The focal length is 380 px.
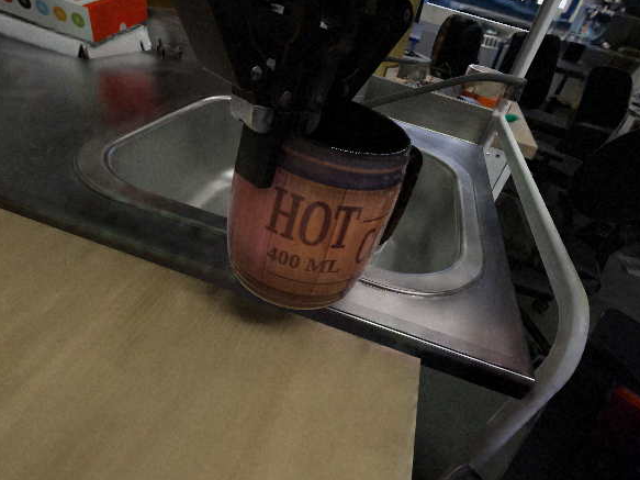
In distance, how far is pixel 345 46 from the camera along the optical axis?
0.527 ft

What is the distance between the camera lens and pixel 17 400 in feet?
0.662

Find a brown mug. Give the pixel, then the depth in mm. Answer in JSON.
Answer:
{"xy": [356, 166], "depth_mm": 174}

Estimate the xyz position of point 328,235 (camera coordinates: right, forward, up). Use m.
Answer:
(0.005, 0.191, 0.002)

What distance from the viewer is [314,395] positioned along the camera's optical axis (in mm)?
236

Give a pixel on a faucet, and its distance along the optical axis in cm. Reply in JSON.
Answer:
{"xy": [515, 91], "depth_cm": 52.4}

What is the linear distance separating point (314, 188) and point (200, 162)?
0.521 meters

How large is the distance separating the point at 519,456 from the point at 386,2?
0.354m

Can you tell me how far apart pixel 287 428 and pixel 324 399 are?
30mm

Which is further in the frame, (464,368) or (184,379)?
(464,368)

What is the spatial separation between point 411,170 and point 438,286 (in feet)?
0.460

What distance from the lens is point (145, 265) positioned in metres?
0.295

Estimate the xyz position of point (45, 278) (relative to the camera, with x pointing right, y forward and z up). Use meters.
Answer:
(-0.188, 0.267, -0.026)

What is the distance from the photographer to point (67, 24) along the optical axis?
62.7 cm

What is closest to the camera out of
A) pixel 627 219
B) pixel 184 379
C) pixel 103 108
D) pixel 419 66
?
pixel 184 379

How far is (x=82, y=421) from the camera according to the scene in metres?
0.200

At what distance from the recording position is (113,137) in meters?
0.447

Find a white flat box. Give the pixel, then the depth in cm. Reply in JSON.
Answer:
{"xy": [65, 43], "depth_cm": 63.9}

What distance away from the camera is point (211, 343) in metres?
0.252

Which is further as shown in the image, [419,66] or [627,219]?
[627,219]
